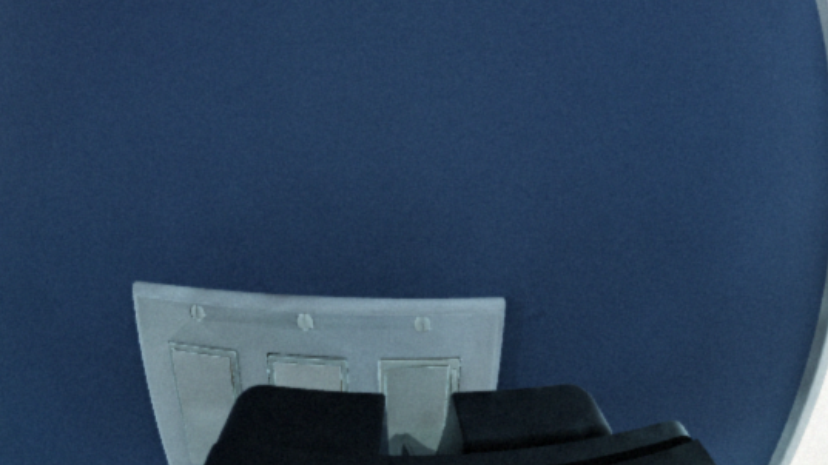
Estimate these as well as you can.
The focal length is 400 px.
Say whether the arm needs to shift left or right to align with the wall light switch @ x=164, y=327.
left
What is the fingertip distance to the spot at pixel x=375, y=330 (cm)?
4.8
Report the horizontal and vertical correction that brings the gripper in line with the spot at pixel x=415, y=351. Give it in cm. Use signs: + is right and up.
[0.6, 3.0]
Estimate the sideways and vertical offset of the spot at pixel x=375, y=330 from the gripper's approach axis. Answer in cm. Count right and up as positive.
[-0.9, 4.0]
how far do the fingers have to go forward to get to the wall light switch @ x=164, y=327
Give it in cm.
1.8
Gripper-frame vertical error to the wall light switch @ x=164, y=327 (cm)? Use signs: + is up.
3.8
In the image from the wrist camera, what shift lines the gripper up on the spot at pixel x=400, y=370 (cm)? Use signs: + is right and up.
[0.0, 2.4]
